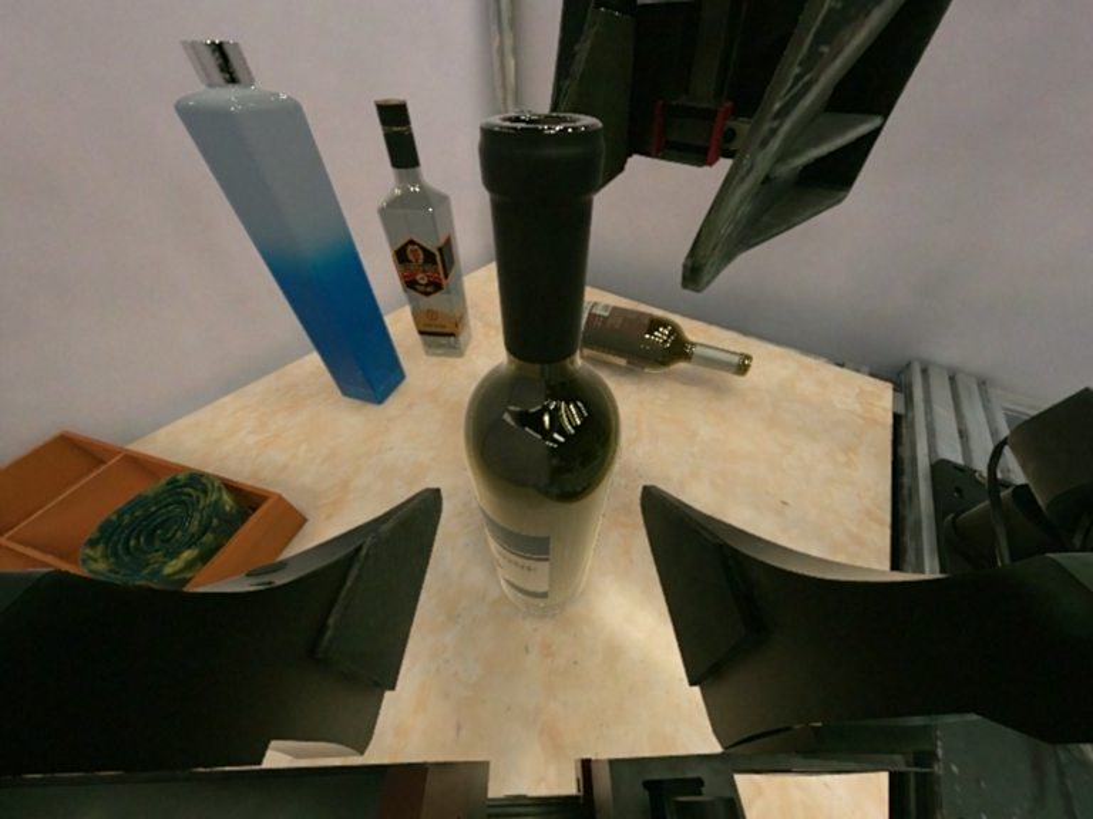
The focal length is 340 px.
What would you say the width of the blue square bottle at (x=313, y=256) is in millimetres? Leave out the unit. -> 82
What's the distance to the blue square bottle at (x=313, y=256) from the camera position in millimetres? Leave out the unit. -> 296
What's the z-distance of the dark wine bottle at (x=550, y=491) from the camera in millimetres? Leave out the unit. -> 131
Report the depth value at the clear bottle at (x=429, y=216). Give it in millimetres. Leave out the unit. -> 354
